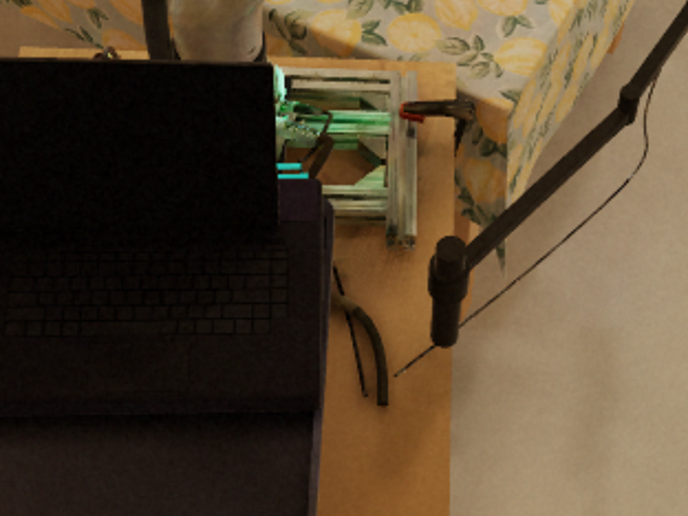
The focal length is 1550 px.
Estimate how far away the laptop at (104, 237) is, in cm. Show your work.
Actual size ≈ 37.1 cm
Edge pixels: (104, 60), (104, 414)
Size in the image = 414 − 60 = 354 px
Distance = focal length × actual size / size in the image = 1550 × 37.1 / 354 = 162.4 cm
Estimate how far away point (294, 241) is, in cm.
173.5
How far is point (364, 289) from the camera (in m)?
1.98
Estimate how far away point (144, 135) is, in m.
1.61
